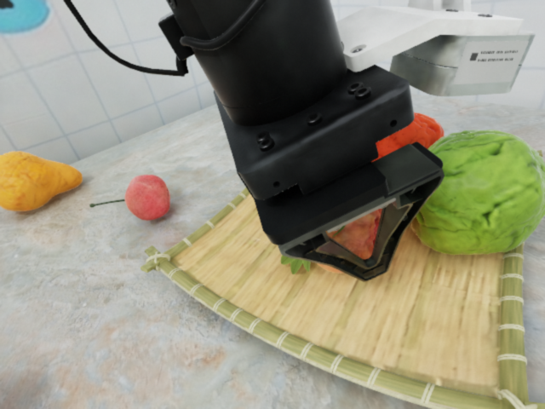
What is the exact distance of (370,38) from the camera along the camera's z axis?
0.410 feet

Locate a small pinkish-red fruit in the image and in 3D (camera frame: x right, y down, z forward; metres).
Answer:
(155, 198), at (-0.105, -0.006, 0.286)

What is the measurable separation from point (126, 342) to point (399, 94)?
0.20 meters

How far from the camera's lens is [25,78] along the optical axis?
0.45 meters

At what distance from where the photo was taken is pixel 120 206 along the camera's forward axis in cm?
33.6

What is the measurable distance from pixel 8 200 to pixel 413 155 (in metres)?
0.39

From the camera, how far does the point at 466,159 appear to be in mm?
168

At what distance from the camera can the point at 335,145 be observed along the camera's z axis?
4.27 inches

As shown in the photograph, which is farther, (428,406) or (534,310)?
(534,310)

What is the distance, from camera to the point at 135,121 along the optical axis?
56.3 centimetres

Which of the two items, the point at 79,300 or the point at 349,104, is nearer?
the point at 349,104

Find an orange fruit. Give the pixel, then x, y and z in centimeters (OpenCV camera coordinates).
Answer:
(25,189), at (-26.1, -1.6, 33.8)

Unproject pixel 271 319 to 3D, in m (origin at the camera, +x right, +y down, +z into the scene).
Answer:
(-0.001, 0.066, 0.183)

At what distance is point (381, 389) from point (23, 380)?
20.3cm

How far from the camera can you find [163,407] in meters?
0.16

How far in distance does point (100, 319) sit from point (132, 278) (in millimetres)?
36

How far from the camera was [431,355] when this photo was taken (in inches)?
5.76

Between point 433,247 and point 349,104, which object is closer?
point 349,104

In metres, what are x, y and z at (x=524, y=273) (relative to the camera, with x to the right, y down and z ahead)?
(0.151, 0.041, 0.191)
